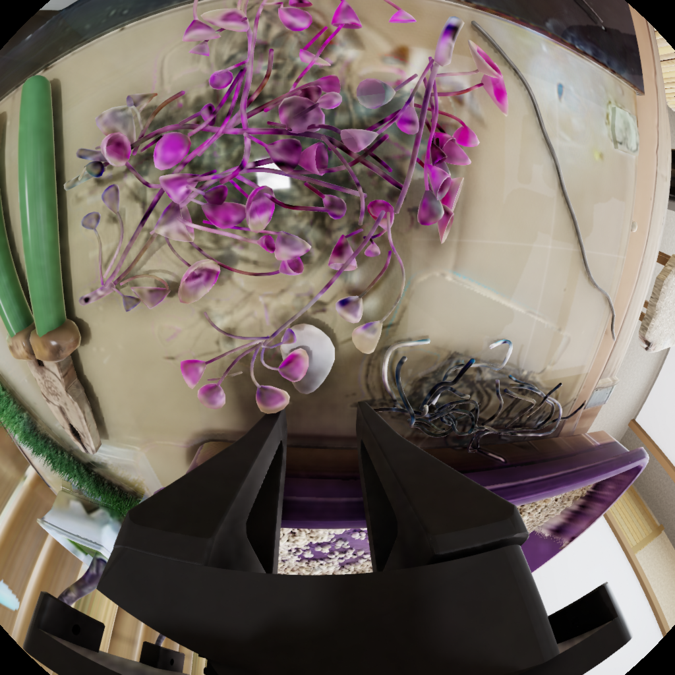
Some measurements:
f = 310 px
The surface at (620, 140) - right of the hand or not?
Yes.
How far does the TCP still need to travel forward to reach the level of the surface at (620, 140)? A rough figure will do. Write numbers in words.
One centimetre.
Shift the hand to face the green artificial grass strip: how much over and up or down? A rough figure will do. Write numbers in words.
Left: nineteen centimetres, then down: four centimetres.
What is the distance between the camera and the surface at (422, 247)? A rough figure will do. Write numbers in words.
Ten centimetres.
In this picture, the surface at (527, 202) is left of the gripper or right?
Right.
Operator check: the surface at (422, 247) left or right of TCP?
Right.
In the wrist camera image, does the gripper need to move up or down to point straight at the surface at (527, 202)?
Up.
